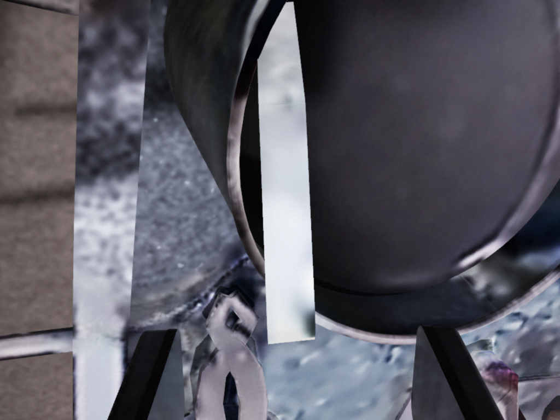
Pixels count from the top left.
How far from the camera would you say the point at (228, 86) is? Tell me briefly.
=> About 8.0 in.
How far from the camera would you say the point at (376, 265) is? Tell me briefly.
=> About 11.4 in.
How far from the camera would you say the point at (161, 390) is? Tell me briefly.
=> About 3.7 in.
How far from the camera would you say the point at (318, 17) is? Tell me briefly.
=> About 8.7 in.
